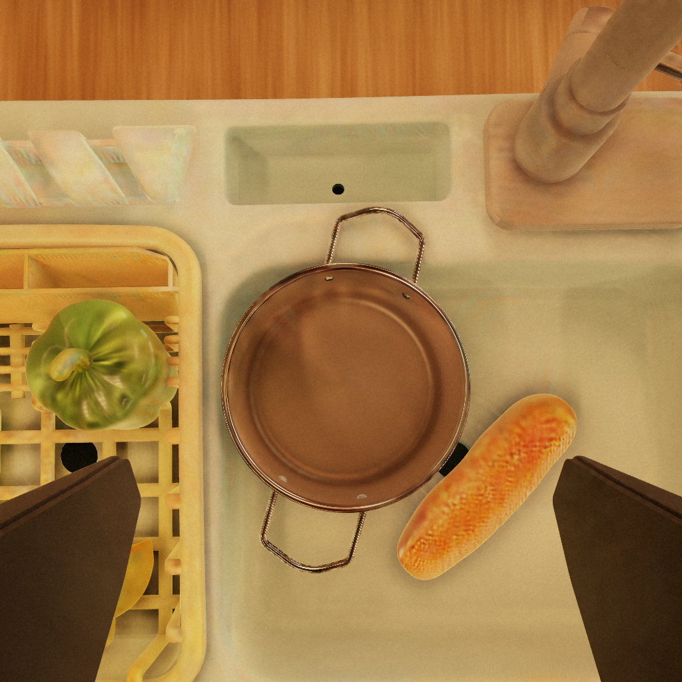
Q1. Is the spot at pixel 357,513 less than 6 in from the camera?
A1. nope

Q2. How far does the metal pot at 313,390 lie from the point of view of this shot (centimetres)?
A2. The camera is 35.8 cm from the metal pot at 313,390.

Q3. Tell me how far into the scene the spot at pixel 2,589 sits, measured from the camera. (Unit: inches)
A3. Its depth is about 3.0 in.

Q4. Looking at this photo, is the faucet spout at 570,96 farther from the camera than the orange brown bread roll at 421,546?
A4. nope

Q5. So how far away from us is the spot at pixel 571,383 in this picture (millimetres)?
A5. Roughly 362 mm.

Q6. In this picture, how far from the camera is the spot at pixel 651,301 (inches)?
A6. The spot at pixel 651,301 sits about 13.9 in away.

